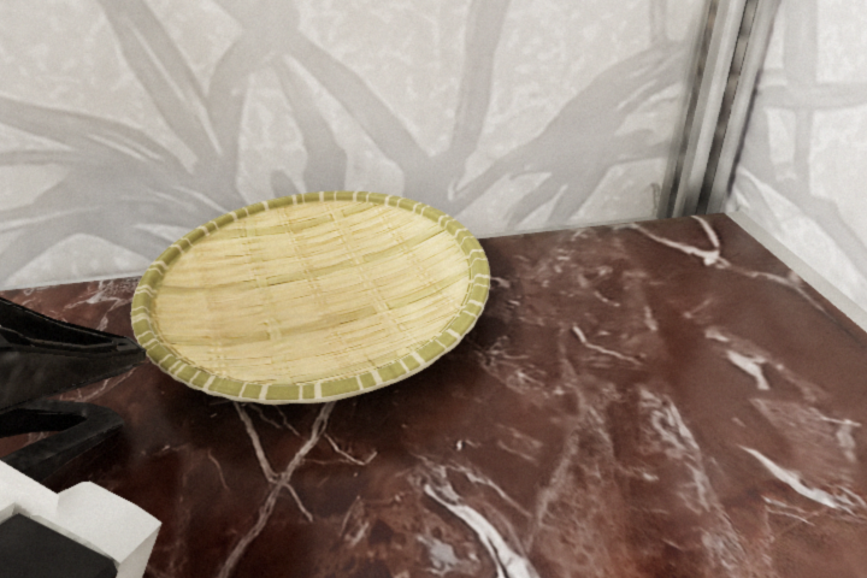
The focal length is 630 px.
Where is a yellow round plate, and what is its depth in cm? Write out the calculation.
Position in the image: (249, 326)
Edge pixels: (132, 327), (488, 268)
Size in the image = sqrt((488 - 132)^2 + (327 - 268)^2) = 361 px
Real size: about 17.1 cm
Depth = focal length * real size / size in the image = 630 * 17.1 / 361 = 29.8 cm
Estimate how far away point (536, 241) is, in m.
0.374
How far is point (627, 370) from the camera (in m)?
0.280
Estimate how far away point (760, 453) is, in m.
0.239
